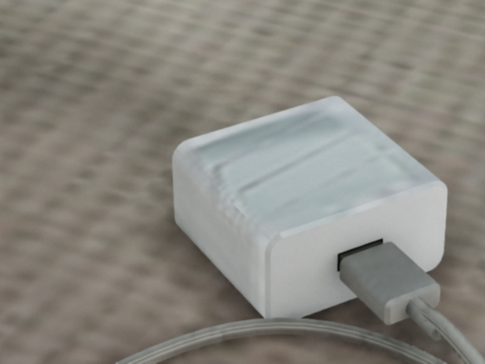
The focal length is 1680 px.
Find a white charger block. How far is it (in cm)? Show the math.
Location: (305, 157)
Edges: (195, 243), (431, 172)
Apparent size = √((431 − 195)² + (243 − 172)²) = 246 px
Real size ≈ 6.2 cm
Depth = focal length × real size ÷ apparent size = 1680 × 6.2 ÷ 246 = 42.3 cm
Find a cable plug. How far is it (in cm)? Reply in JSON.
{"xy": [379, 277], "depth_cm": 39.3}
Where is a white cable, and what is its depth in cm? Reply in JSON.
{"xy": [207, 339], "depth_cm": 39.7}
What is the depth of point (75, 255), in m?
0.43
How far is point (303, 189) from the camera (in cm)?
40.6
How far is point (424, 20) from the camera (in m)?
0.54
